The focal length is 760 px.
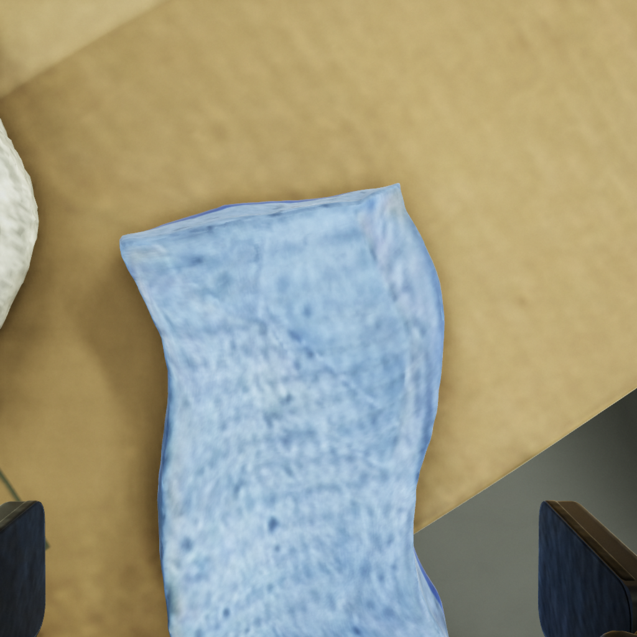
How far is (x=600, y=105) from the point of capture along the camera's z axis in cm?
18.5

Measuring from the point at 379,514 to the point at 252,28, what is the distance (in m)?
0.12

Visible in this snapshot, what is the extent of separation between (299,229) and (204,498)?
0.203 feet

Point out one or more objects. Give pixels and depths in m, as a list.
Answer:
- blue sponge [288,432]: 0.166 m

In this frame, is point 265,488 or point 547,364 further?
point 547,364

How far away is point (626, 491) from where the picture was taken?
46.2 cm

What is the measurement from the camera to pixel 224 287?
16.3 centimetres

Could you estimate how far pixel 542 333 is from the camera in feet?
0.61

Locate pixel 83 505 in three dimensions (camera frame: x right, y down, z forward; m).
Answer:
(-0.058, 0.046, 0.188)

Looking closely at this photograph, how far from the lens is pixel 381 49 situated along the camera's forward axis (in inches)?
7.19

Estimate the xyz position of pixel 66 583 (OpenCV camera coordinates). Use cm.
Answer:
(-6.3, 6.6, 18.8)

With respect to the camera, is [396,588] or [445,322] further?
[445,322]

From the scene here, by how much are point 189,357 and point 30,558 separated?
55 mm

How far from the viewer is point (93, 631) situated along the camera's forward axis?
0.618 ft

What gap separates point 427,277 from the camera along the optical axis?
0.534 feet

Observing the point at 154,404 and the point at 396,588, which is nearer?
the point at 396,588

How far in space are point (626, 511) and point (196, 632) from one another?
0.37 m

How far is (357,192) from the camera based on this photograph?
172 mm
